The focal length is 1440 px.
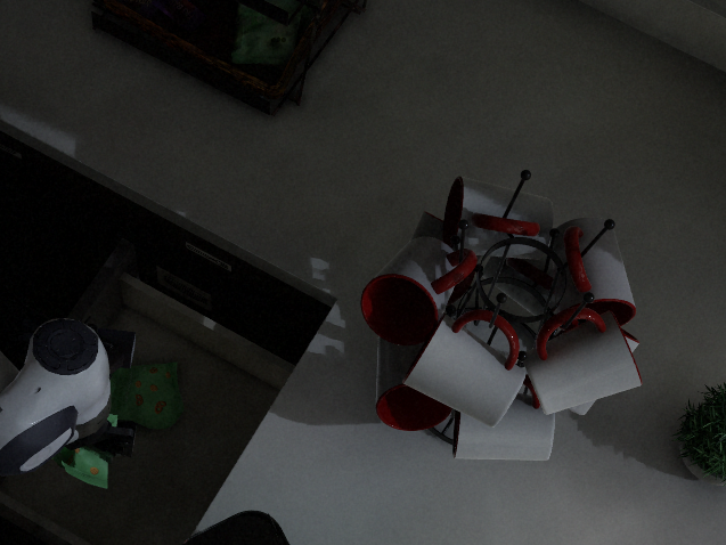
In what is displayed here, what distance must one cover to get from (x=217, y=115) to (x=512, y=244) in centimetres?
54.1

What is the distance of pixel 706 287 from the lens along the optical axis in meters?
1.922

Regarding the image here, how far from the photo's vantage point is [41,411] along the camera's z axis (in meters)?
1.499

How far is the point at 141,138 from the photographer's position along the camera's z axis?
1.955m

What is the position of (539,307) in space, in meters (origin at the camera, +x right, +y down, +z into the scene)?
(0.213, 0.042, 1.734)

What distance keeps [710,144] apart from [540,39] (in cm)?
28.4

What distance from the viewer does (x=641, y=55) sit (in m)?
2.073

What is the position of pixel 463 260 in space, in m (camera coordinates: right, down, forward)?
(0.108, -0.013, 1.547)

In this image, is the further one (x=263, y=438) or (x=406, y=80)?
(x=406, y=80)

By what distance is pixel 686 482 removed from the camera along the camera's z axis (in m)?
1.804

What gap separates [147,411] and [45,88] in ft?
1.531

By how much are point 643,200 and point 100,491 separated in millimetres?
834

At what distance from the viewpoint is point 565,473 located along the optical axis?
1.797 metres

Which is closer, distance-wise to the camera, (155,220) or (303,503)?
(303,503)

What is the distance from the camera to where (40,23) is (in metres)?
2.021

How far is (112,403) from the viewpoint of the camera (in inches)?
76.40
